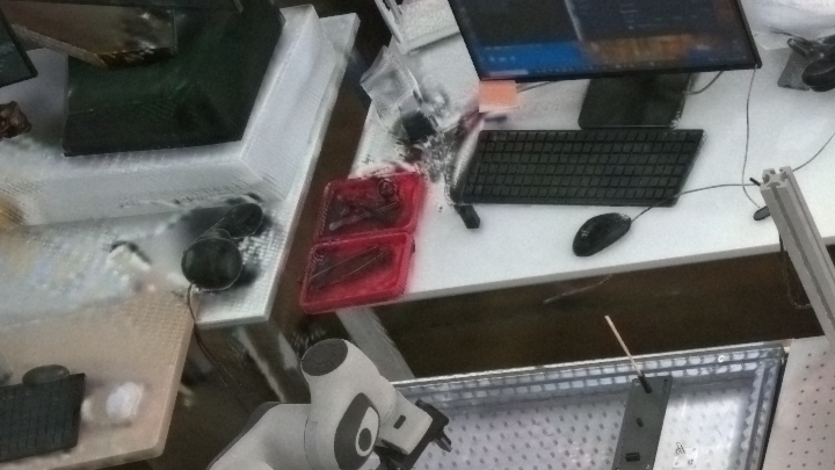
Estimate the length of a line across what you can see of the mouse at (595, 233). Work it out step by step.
Actual span ~ 11.0 cm
Edges: (571, 249), (627, 215)
Apparent span = sqrt((627 - 571)**2 + (249 - 215)**2) = 66 px
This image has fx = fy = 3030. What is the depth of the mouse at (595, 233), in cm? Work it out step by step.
Distance from the camera = focal length * actual span / apparent span = 3030 * 11.0 / 66 = 505.0 cm
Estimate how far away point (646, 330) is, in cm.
606.1
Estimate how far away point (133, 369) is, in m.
5.373
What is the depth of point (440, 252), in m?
5.325
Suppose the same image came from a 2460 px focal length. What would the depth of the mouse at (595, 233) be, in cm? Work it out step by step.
Distance from the camera = focal length * actual span / apparent span = 2460 * 11.0 / 66 = 410.0 cm
